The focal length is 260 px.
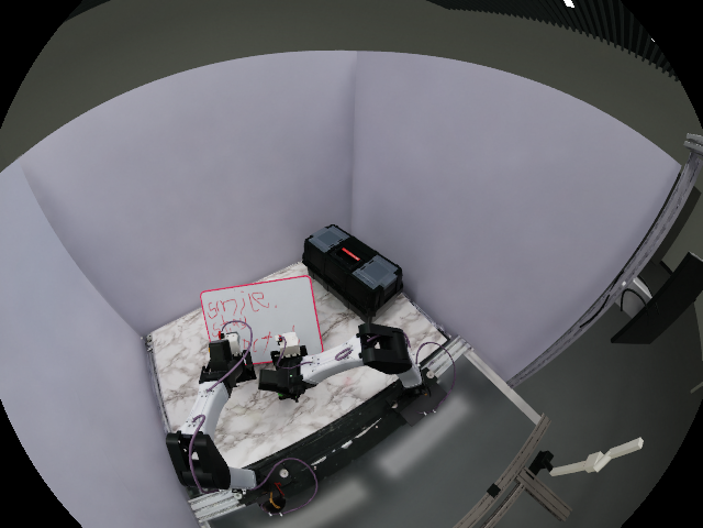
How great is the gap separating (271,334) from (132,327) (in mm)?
703

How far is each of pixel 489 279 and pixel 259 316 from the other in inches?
30.76

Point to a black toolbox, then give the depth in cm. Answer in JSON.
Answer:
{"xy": [356, 273], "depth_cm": 93.3}

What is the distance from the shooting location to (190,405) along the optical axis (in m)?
0.727

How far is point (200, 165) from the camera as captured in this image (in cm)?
71.6

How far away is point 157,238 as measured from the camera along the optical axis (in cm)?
75.2

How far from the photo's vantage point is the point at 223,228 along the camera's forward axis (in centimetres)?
91.3

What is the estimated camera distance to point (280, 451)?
0.668 meters

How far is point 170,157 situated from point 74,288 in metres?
0.559

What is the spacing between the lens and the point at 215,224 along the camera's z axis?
0.884 m

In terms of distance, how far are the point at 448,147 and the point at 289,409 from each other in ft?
3.196

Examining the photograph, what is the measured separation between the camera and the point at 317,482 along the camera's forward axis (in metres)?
0.593

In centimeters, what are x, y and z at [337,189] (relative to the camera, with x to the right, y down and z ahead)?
(-6.2, -33.7, 114.6)

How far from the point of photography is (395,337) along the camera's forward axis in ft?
1.814

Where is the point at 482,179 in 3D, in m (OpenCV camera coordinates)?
(0.364, -0.233, 0.631)

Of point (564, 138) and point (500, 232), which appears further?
point (500, 232)

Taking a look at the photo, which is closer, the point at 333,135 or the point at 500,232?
the point at 500,232

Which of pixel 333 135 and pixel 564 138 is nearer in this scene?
pixel 564 138
